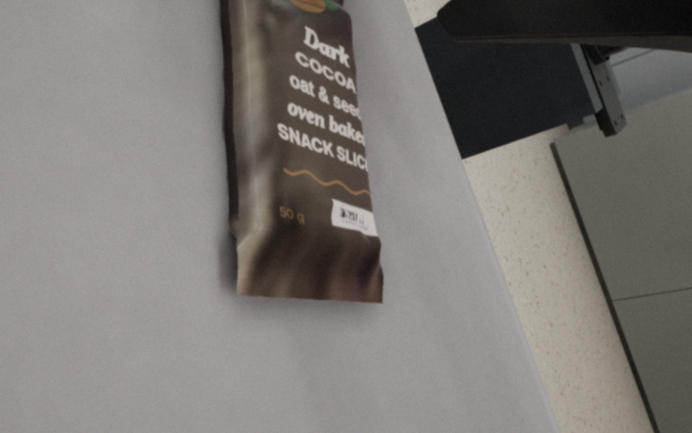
The dark brown snack bar at column 323, row 173 lies at roughly 190mm from the camera.
Of the pair pixel column 19, row 211 and pixel column 427, row 83, the one farther out is pixel column 427, row 83.
Of pixel column 54, row 293 and pixel column 591, row 1, the more distant from the viewpoint is pixel column 591, row 1.
Measured from the camera, pixel column 359, row 320 is 205mm away.
